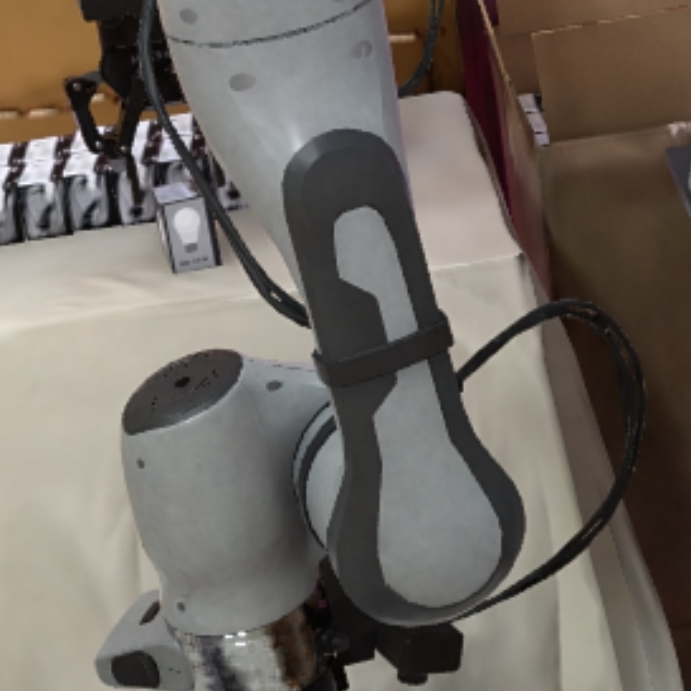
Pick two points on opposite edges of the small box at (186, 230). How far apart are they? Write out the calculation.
Actual size ~ 7.0 cm
Edge pixels: (177, 182), (195, 270)
Size in pixels = sqrt((195 - 177)**2 + (270 - 182)**2) = 90 px
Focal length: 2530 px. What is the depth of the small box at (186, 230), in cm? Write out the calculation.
Distance from the camera = focal length * actual size / size in pixels = 2530 * 7.0 / 90 = 196.8 cm
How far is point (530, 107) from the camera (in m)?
2.425
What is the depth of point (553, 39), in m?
2.080
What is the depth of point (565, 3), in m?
2.432
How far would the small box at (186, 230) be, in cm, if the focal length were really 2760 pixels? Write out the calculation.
Distance from the camera = focal length * actual size / size in pixels = 2760 * 7.0 / 90 = 214.7 cm
